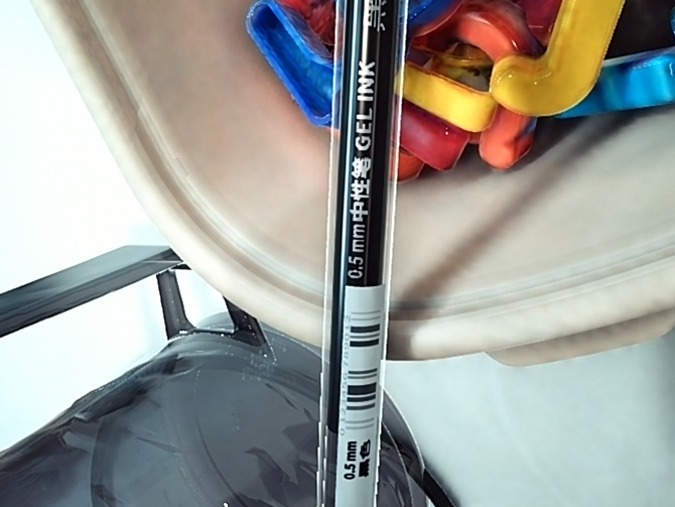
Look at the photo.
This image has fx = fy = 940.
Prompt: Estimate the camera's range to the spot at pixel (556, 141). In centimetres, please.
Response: 14 cm.

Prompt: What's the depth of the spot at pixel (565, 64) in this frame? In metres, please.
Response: 0.12 m.

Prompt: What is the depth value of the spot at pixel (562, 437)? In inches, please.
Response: 7 in.

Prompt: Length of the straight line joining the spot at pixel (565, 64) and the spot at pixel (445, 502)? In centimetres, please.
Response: 11 cm.

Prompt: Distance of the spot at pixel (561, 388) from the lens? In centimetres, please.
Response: 17 cm.

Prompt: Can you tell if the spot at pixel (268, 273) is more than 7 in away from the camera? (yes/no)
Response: No.

